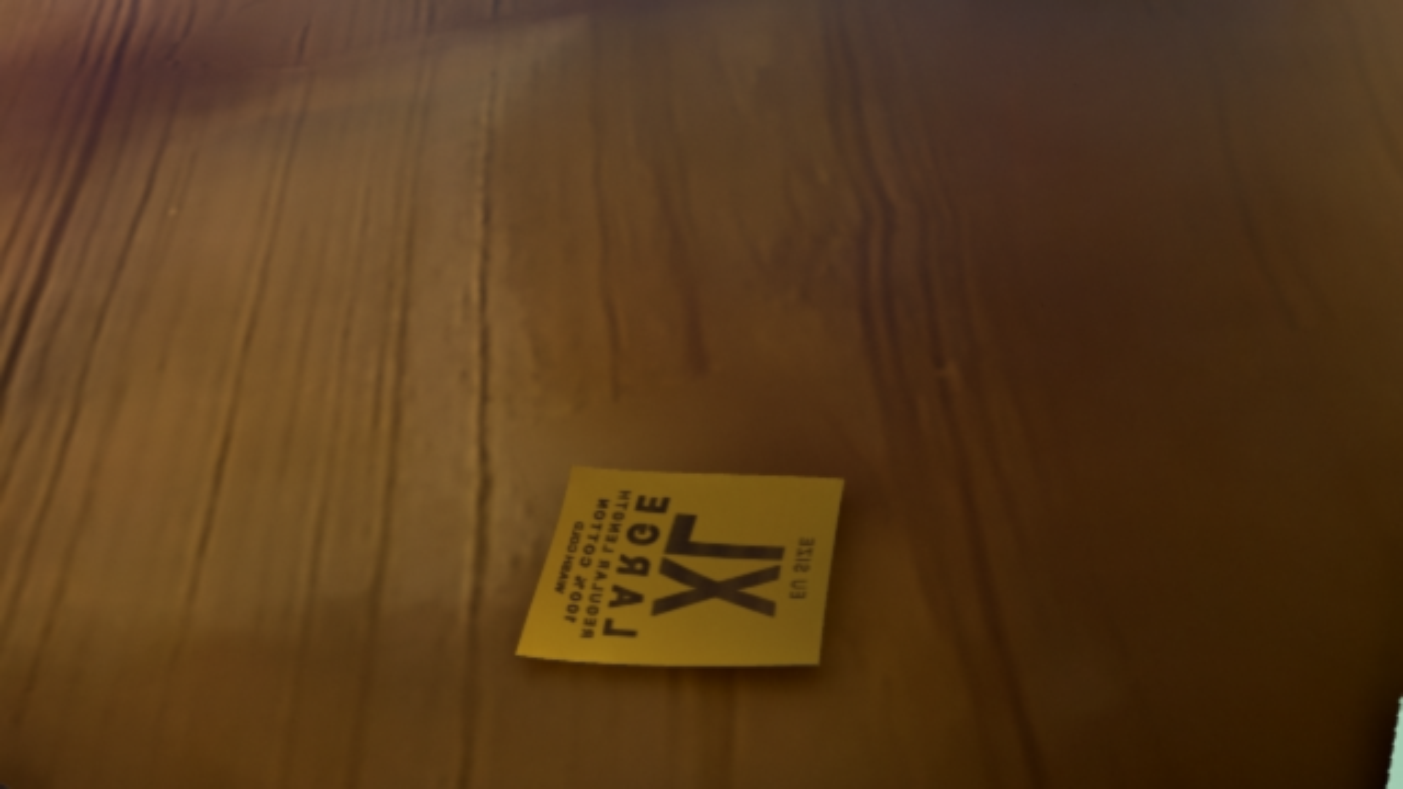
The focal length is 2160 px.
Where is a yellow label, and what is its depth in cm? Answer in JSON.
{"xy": [739, 592], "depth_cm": 27.9}
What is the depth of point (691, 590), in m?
0.280
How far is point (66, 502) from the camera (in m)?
0.304
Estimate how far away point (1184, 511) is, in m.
0.291
